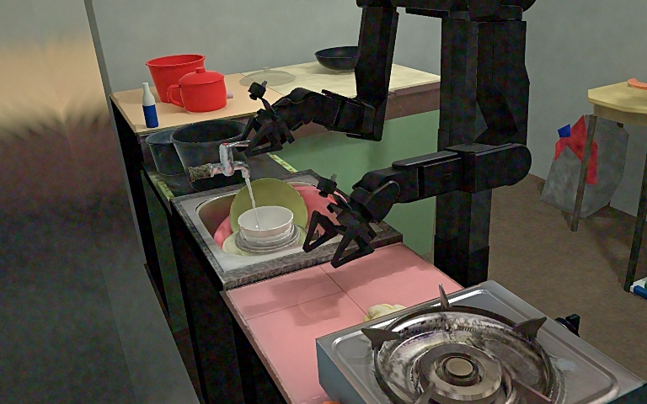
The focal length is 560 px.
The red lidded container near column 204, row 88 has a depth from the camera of 2.04 m.
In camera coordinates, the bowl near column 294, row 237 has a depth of 1.34 m.
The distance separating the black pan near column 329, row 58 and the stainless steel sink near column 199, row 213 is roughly 1.27 m.
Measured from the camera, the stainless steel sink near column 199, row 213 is 1.47 m away.
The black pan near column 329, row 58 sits 2.49 m from the camera.
